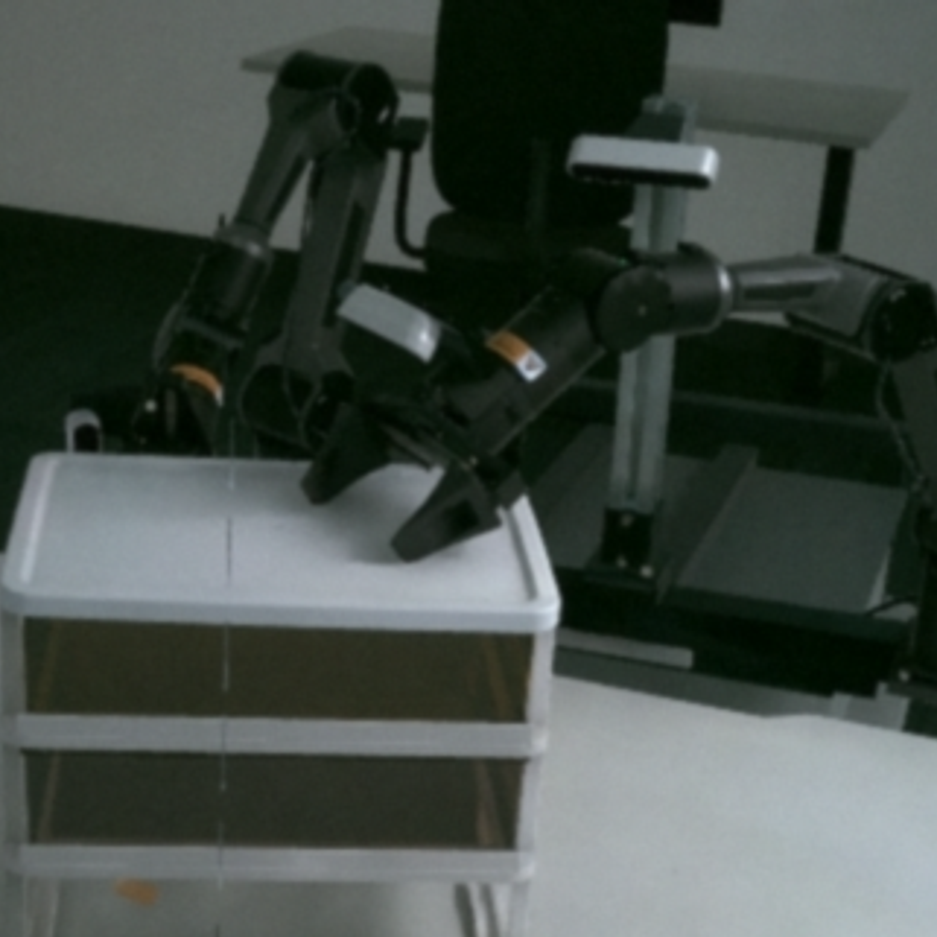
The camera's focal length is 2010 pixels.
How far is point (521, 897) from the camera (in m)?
1.311
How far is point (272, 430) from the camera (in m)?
1.834
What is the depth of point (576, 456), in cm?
235.1
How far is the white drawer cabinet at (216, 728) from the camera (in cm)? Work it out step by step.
True size ~ 33.4 cm
Endpoints: (0, 725), (548, 735)
Apparent size = sqrt((548 - 0)**2 + (735 - 725)**2) = 548 px
Depth = focal length * true size / apparent size = 2010 * 33.4 / 548 = 122.5 cm
